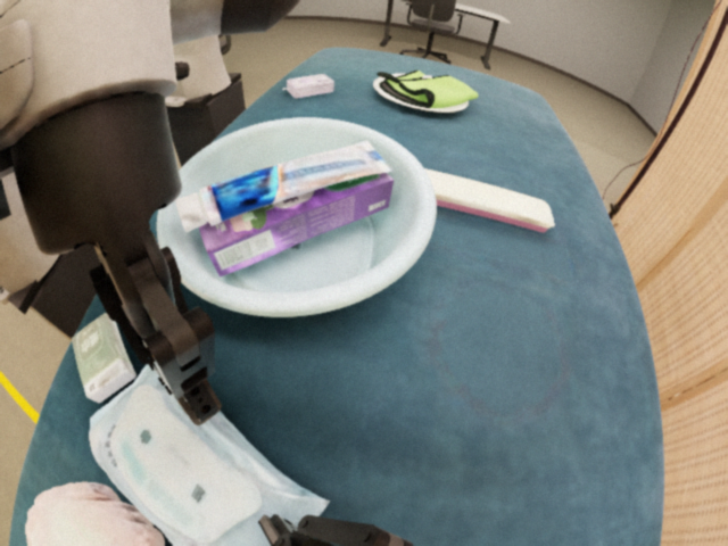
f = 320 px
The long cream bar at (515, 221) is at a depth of 38.1 cm.
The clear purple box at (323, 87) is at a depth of 56.1 cm.
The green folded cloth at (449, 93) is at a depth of 53.8 cm.
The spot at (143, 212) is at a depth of 9.4 cm.
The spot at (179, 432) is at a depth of 17.2 cm.
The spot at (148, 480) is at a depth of 14.7 cm.
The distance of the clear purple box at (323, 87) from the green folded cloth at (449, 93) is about 25.1 cm.
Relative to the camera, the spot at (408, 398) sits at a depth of 25.4 cm.
